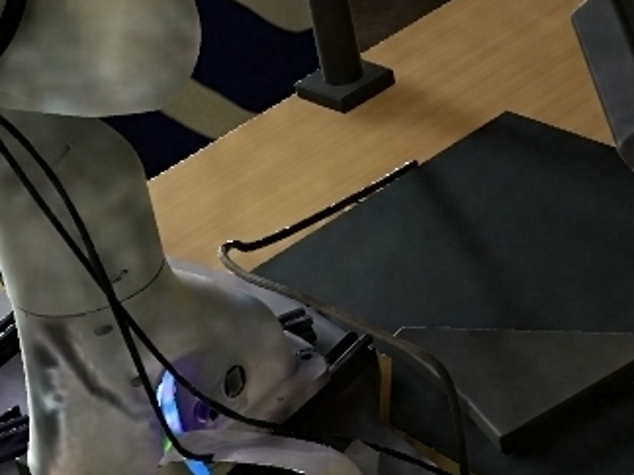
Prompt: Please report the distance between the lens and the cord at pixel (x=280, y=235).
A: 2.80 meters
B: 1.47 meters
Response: A

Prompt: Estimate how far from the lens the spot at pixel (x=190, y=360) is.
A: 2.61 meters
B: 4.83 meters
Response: A

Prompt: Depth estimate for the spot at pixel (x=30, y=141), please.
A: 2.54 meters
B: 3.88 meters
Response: A

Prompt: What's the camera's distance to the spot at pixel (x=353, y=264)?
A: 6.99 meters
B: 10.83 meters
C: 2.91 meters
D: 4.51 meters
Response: C

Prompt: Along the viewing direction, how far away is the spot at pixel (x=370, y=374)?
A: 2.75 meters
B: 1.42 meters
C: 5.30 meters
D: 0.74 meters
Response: A

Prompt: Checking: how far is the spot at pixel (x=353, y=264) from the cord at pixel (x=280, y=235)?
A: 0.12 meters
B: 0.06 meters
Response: A

